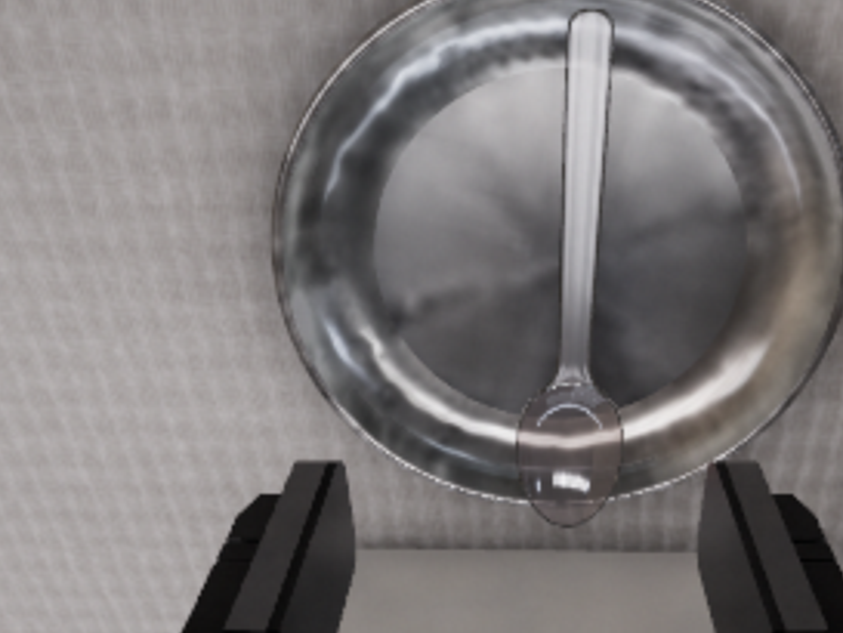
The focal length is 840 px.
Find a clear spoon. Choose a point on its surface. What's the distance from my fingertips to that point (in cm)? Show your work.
Where the fingertips would meet: at (526, 516), depth ≈ 13.2 cm
Clear spoon: at (563, 473), depth ≈ 23.9 cm
Forward = object depth - fingertip depth = 23.9 - 13.2 = 10.7 cm
Right of the fingertips ≈ 1.0 cm
Down from the fingertips ≈ 0.0 cm
Straight-line distance = sqrt(forward^2 + right^2 + down^2) = sqrt(10.7^2 + 1.0^2 + 0.0^2) = 10.7 cm
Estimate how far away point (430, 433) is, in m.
0.241
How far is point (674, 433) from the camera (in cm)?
24.1
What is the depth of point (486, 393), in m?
0.238
